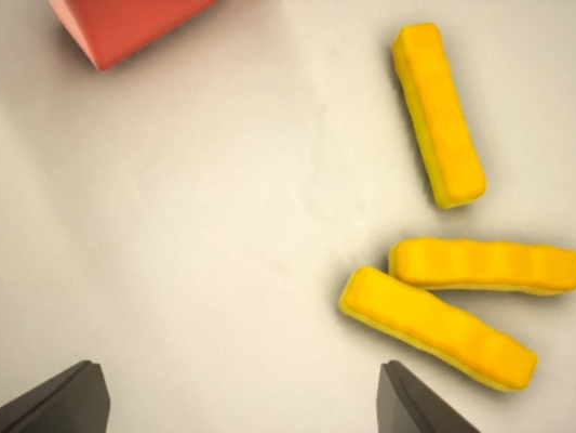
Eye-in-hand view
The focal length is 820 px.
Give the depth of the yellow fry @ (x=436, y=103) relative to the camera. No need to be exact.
Approximately 22cm
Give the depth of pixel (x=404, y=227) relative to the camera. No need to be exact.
Approximately 23cm
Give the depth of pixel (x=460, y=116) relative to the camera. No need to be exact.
Approximately 22cm
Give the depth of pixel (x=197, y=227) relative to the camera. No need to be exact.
Approximately 22cm
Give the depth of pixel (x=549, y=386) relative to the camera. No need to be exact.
Approximately 22cm
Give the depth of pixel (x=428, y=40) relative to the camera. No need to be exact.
Approximately 23cm
